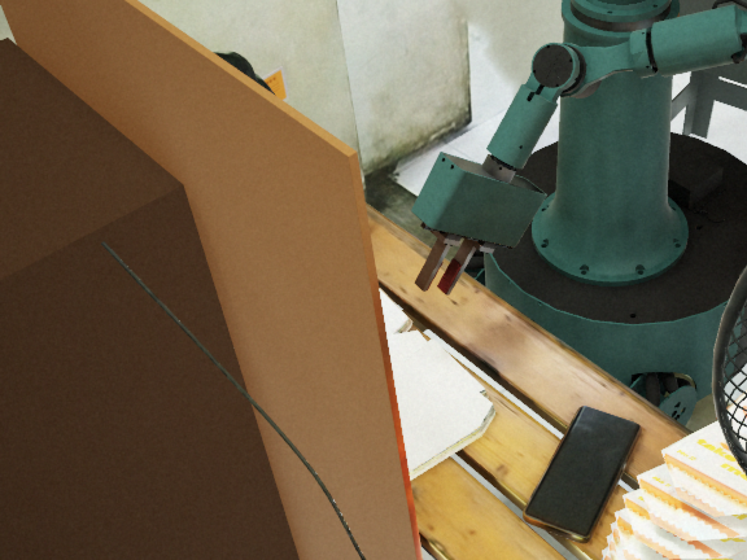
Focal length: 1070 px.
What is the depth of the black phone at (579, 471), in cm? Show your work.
Real size: about 7.9 cm
Endpoints: (551, 458), (614, 488)
Size in pixels = sqrt((614 - 551)^2 + (488 - 458)^2) = 70 px
Distance = focal length * real size / size in pixels = 1070 * 7.9 / 70 = 120.8 cm
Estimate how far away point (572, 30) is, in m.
1.421
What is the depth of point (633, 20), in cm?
138.5
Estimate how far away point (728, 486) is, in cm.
92.3
